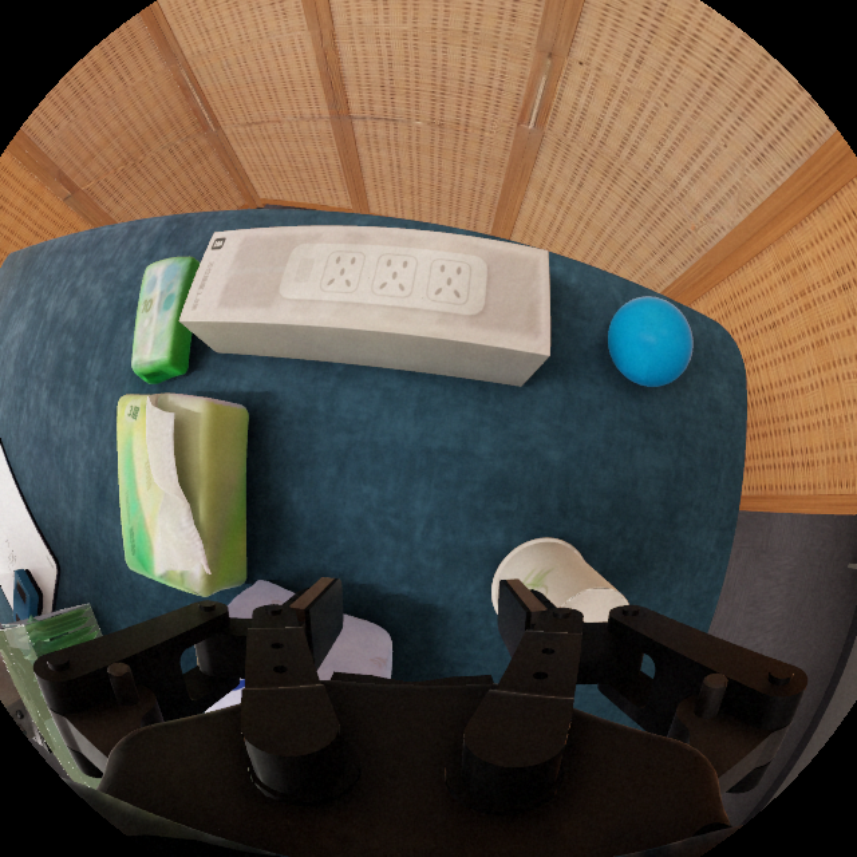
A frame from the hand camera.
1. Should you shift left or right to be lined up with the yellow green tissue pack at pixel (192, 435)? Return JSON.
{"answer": "left"}
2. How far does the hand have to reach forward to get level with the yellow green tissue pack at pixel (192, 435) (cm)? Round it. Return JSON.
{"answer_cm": 6}
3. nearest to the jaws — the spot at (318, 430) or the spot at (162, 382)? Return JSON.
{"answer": "spot at (318, 430)"}
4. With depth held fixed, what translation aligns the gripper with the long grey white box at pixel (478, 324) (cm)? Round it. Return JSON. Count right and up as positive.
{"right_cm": 3, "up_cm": 13}
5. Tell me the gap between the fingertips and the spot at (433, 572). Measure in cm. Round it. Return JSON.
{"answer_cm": 12}
